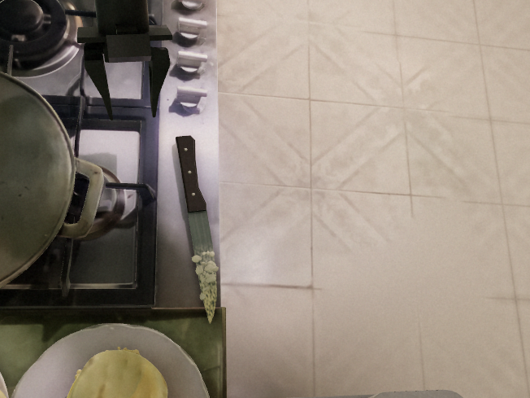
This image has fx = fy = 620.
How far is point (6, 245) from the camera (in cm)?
71.5
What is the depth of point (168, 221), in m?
0.801
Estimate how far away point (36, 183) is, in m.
0.748
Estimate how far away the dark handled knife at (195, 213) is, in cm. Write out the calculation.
Physical size ≈ 24.3 cm
Edge pixels: (181, 136), (214, 313)
Size in pixels = √((214 − 181)² + (313 − 136)²) = 180 px
Depth = focal length × physical size / size in pixels = 620 × 24.3 / 180 = 83.7 cm
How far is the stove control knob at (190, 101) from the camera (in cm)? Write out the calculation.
Physical size ≈ 4.0 cm
Edge pixels: (176, 100), (205, 102)
Size in pixels = √((205 − 176)² + (102 − 100)²) = 29 px
Depth = focal length × physical size / size in pixels = 620 × 4.0 / 29 = 85.5 cm
